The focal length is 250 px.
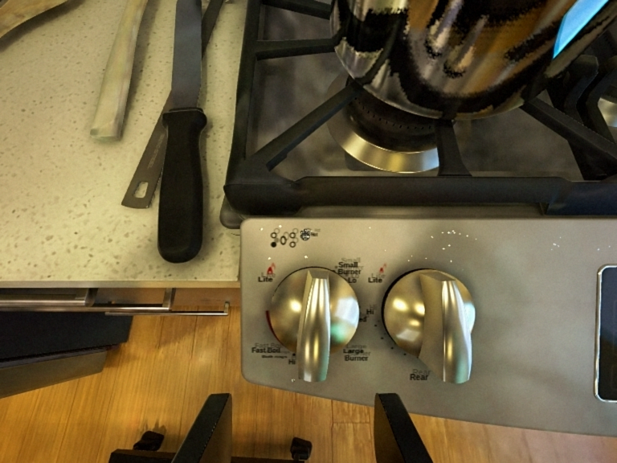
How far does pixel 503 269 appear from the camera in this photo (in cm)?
15.7

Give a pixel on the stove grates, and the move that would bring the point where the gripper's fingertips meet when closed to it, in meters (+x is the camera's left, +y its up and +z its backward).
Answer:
(242, 178), offset (0.040, 0.091, -0.076)

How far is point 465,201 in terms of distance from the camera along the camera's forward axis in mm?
158

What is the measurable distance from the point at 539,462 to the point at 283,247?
134.1cm

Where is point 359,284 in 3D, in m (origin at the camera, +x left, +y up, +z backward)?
(-0.032, -0.033, -0.157)

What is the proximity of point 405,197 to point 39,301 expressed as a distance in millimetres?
348

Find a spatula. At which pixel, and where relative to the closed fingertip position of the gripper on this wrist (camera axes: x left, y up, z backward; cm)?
(104, 110), offset (17.4, 16.2, -13.6)

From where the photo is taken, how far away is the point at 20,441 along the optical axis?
88.5 centimetres

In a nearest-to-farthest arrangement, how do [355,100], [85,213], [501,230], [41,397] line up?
[501,230] → [85,213] → [355,100] → [41,397]

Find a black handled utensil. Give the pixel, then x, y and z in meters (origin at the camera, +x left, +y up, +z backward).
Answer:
(191, 122), at (0.094, 0.088, -0.200)

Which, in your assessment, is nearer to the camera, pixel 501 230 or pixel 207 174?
pixel 501 230

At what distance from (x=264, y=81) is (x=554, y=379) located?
0.992ft

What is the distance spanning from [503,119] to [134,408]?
4.349 feet

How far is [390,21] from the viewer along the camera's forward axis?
0.120m

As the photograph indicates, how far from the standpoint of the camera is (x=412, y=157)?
0.775 ft

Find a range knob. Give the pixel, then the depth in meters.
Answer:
(319, 294), 0.122 meters

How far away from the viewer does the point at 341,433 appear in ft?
2.937

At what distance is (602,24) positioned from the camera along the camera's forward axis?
0.359 feet

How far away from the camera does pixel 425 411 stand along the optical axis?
0.523 feet

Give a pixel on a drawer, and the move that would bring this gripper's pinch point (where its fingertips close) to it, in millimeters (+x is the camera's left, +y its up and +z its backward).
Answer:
(8, 299), offset (294, -8, -167)

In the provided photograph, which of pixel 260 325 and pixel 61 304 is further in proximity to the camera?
pixel 61 304

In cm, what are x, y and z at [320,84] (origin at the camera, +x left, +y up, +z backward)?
(-1.3, 16.2, -27.4)
